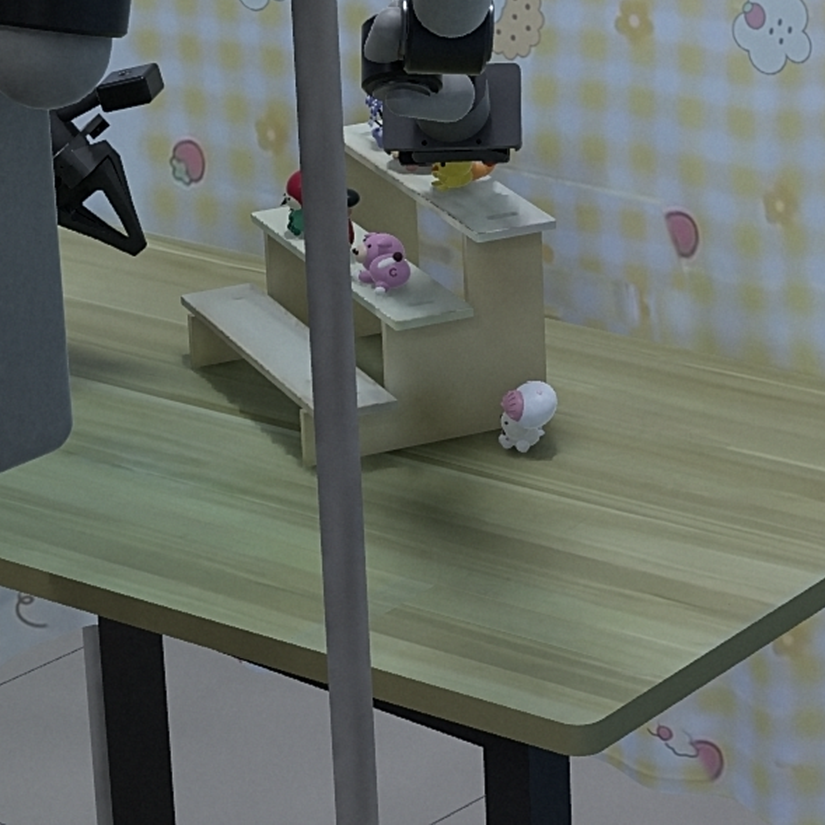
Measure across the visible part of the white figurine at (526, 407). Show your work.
Actual size ≈ 5.5 cm
Endpoints: (508, 448), (539, 381)
Size in the image = √((539 - 508)² + (448 - 381)²) = 74 px
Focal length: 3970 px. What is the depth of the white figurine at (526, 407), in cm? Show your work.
Depth = focal length × actual size / size in the image = 3970 × 5.5 / 74 = 295.1 cm
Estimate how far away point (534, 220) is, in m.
2.916
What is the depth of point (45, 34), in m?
2.341
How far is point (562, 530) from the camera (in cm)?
278.7
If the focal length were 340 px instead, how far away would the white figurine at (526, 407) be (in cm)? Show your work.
Depth = focal length × actual size / size in the image = 340 × 5.5 / 74 = 25.3 cm
